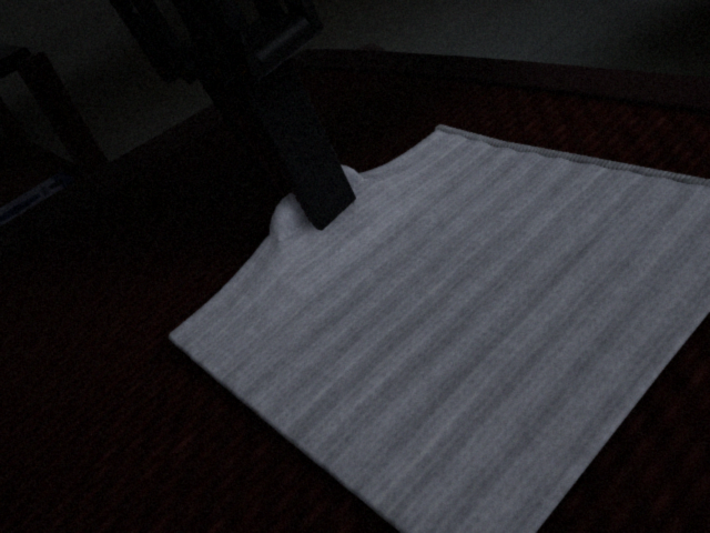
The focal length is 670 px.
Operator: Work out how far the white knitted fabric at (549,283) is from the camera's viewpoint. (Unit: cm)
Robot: 23.1
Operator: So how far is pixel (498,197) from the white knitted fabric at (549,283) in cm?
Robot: 6.2
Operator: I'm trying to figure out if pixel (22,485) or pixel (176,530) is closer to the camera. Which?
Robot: pixel (176,530)
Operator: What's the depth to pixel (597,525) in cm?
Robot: 16.9
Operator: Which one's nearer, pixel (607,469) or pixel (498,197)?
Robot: pixel (607,469)
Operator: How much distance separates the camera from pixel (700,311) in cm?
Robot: 20.2
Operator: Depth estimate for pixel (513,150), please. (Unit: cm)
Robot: 30.7
